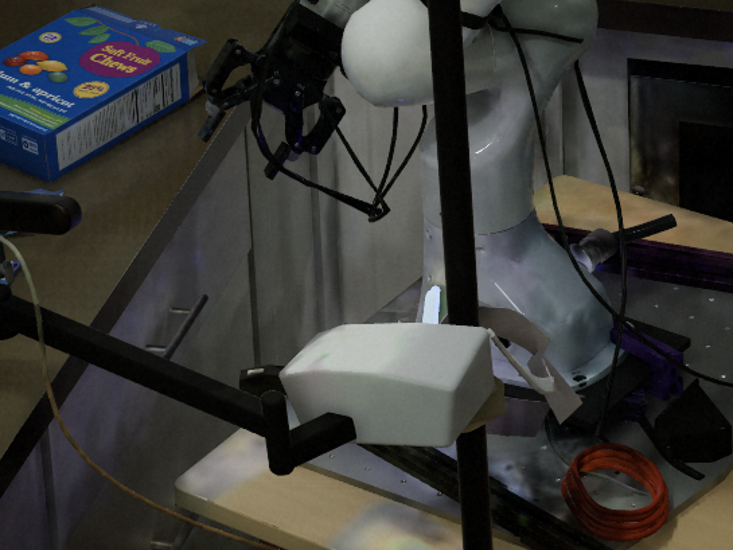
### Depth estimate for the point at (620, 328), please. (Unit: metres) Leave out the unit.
3.93

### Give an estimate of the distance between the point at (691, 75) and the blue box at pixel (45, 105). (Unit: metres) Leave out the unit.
0.78

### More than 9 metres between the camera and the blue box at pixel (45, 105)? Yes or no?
No.

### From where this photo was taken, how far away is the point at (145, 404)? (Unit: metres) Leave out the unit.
4.19

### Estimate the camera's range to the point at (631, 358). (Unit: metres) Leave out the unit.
3.99

